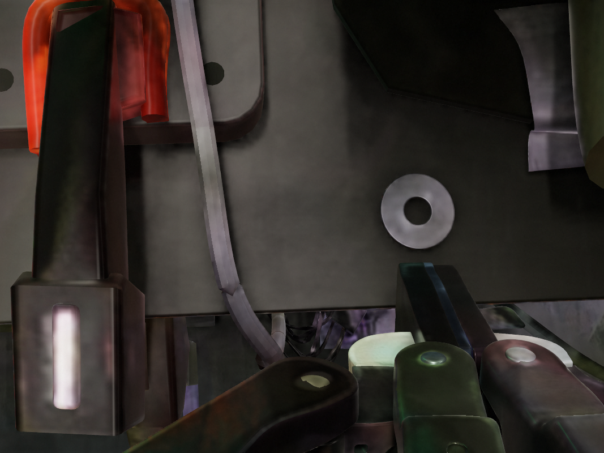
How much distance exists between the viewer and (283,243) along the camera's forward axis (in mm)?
207

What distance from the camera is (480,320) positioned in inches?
5.56

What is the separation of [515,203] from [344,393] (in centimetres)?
11.3

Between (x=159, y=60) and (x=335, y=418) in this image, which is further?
(x=159, y=60)

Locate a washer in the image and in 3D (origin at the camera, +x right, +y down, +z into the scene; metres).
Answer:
(410, 191), at (0.027, -0.009, 0.208)

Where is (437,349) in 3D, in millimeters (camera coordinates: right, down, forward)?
(20, 18, 124)

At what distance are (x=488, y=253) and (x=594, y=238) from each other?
0.089 feet

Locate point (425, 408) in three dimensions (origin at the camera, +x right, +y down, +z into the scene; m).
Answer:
(0.016, 0.023, 0.107)

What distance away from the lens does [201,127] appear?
187mm

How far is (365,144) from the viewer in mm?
212

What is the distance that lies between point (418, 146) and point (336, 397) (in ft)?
0.371

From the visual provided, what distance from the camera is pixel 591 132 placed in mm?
175

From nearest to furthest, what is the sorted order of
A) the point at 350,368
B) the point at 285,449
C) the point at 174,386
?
the point at 285,449
the point at 350,368
the point at 174,386

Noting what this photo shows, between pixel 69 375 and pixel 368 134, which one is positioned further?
pixel 368 134

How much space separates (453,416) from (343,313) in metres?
0.923

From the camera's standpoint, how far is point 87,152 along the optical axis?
172mm

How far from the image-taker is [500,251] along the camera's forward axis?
8.22 inches

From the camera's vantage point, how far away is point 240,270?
0.674ft
